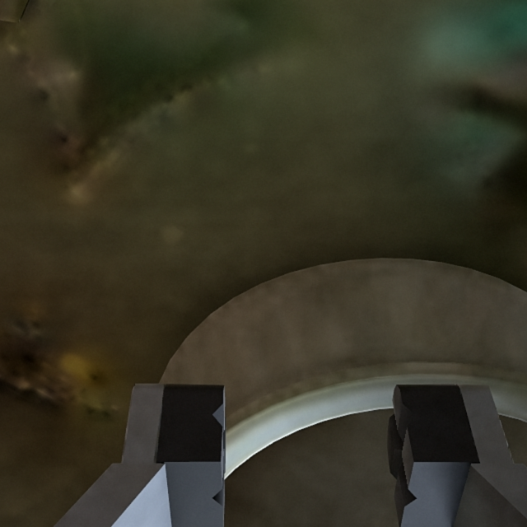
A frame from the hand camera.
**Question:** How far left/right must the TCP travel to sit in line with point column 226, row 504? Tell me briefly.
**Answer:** Should be 1.7 centimeters left.

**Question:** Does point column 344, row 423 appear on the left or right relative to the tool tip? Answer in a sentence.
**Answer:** I'd say right.

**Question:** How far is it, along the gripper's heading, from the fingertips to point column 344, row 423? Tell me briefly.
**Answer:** 8.0 centimeters in the pointing direction.

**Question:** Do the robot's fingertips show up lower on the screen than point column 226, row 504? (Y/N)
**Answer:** N.

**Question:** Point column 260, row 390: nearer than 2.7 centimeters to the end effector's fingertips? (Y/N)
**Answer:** N

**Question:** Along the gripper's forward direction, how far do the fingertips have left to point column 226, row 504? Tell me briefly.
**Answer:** Still 6.1 centimeters.

